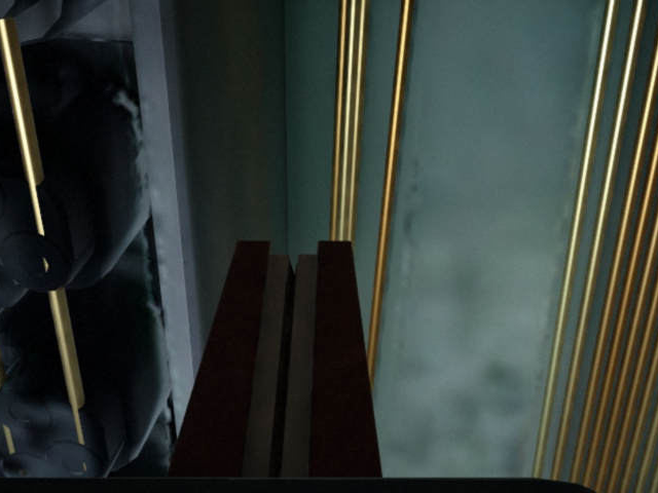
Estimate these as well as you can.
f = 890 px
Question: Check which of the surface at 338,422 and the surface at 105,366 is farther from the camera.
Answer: The surface at 105,366

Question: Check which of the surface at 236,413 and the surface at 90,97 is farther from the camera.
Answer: The surface at 90,97

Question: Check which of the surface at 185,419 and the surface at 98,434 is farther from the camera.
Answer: The surface at 98,434

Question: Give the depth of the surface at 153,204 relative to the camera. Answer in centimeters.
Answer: 12.7 centimeters

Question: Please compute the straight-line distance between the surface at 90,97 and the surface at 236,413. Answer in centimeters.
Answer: 8.8 centimeters

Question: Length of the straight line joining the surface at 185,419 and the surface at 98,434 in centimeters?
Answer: 8.9 centimeters

